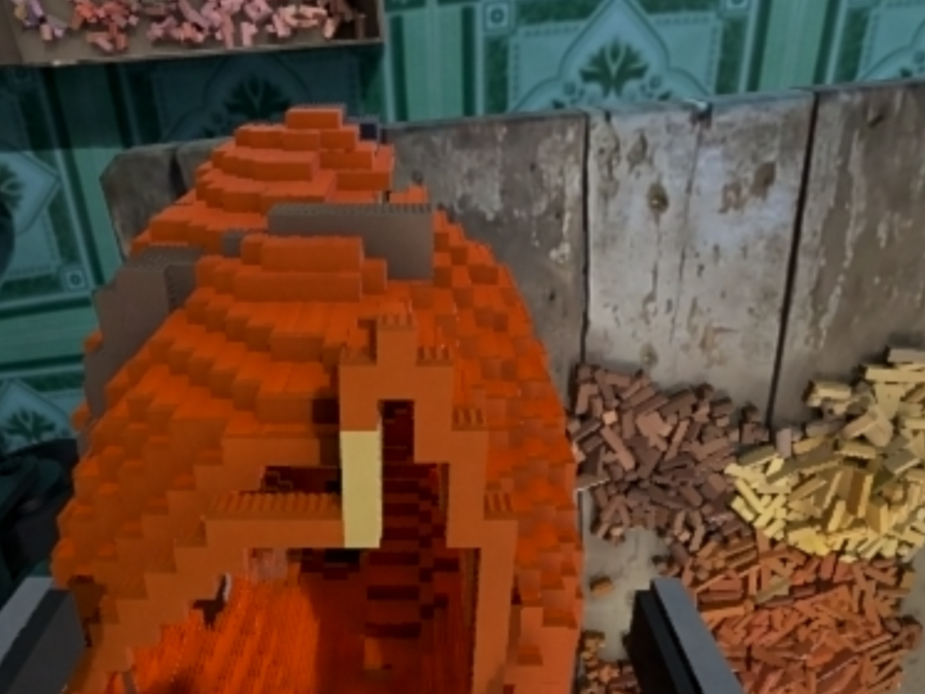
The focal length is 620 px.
1. Along the approach vector, what's the offset from the TCP to the spot at pixel [611, 534] (metres)? Roughly is fine. Use a full sentence.
Moving straight along its axis, the tool tip reaches the level of the spot at pixel [611, 534] after 0.20 meters.
2. How far is the spot at pixel [611, 534] laterally from where the fingertips are (metres)? Roughly is fine. Use a full sentence.
Measured left/right from the fingertips, the spot at pixel [611, 534] sits 0.12 meters right.
